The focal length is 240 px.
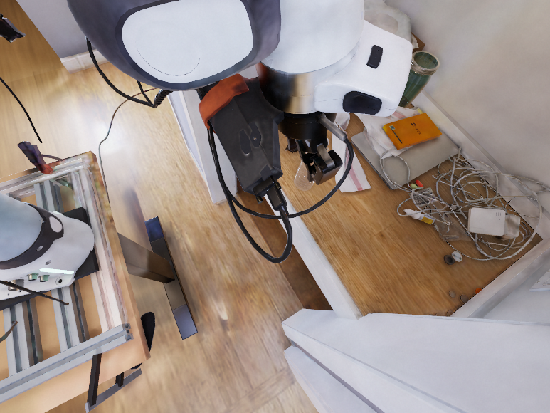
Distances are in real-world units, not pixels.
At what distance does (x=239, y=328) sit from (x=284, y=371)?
29.3cm

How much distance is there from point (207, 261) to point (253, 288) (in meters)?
0.29

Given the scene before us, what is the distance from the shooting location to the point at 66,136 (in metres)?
1.50

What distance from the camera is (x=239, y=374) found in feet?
3.72

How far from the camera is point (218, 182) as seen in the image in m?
1.25

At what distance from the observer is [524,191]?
29.23 inches

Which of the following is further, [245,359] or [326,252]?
[245,359]

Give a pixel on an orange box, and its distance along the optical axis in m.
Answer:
(411,131), 0.806 m

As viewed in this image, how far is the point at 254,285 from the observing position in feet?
4.25

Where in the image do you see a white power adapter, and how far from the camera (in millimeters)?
(479,216), 703 millimeters

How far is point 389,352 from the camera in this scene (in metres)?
0.37

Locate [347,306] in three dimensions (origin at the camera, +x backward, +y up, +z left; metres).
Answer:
(-0.624, -0.257, -0.180)

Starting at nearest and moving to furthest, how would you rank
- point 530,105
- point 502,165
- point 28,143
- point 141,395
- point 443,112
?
point 28,143
point 530,105
point 502,165
point 443,112
point 141,395

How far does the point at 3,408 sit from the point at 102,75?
687 millimetres

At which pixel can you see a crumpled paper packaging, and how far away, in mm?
(372,6), 766 mm

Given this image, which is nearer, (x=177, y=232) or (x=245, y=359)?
(x=245, y=359)

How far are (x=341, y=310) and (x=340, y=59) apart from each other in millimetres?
648

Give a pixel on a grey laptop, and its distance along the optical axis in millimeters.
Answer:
(420,161), 787 millimeters

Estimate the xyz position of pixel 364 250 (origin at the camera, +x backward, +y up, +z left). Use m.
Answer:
(-0.668, -0.120, -0.238)

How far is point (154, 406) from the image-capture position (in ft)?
3.43

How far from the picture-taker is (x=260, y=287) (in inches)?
51.01

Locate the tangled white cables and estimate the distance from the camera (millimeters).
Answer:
[453,208], 733 millimeters
